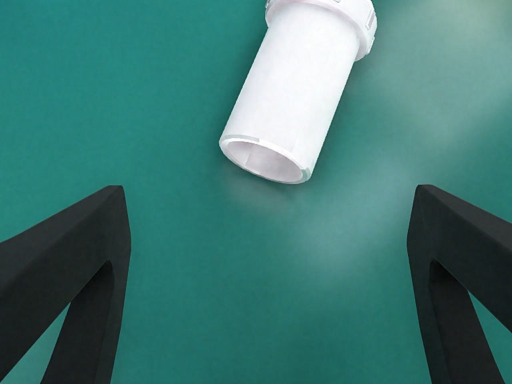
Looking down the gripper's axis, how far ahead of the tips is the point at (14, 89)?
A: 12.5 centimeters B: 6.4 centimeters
B

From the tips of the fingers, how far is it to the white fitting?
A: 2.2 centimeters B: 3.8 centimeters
B

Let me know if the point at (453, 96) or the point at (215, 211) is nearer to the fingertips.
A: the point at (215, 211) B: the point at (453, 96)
A

